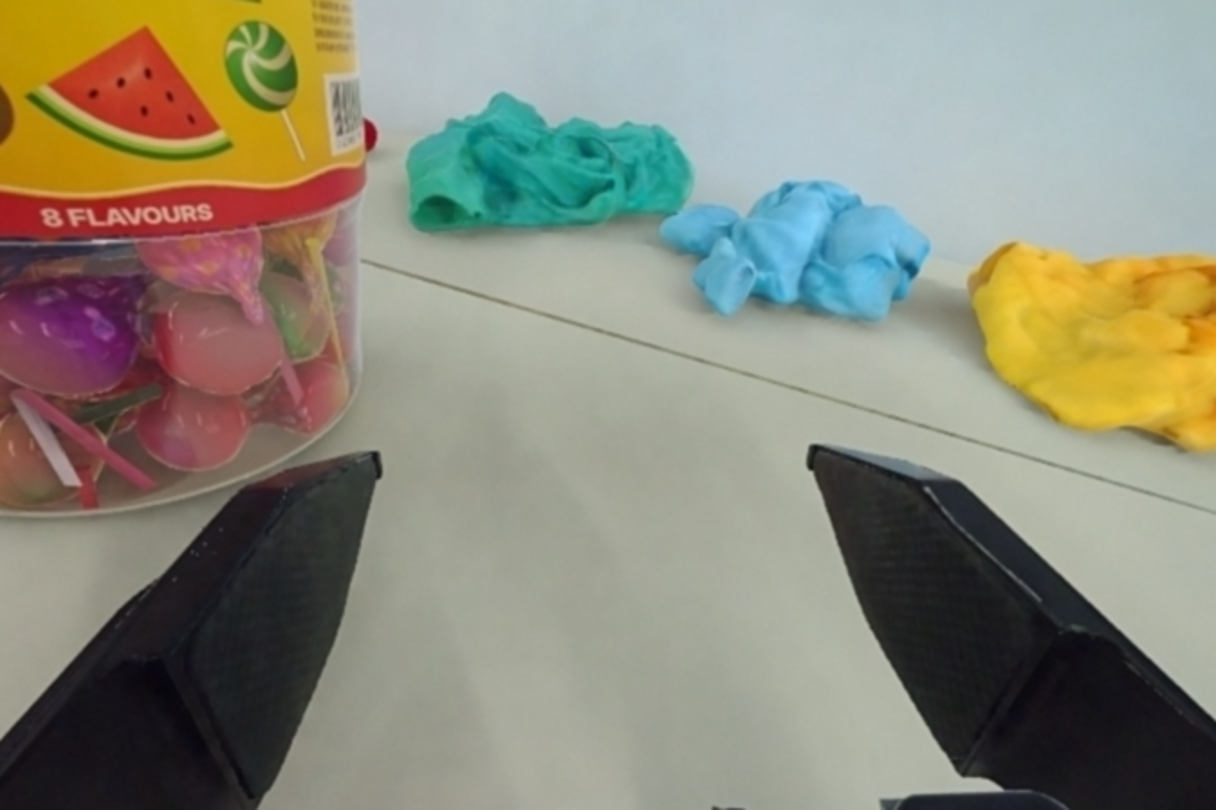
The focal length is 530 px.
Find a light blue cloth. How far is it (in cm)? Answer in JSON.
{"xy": [767, 255], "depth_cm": 37.4}
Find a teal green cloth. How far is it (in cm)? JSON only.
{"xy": [509, 179], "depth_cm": 41.7}
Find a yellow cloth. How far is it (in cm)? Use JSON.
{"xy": [1101, 329], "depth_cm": 31.2}
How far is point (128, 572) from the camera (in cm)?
13.8
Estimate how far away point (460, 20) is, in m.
0.647
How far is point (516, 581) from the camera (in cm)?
15.5
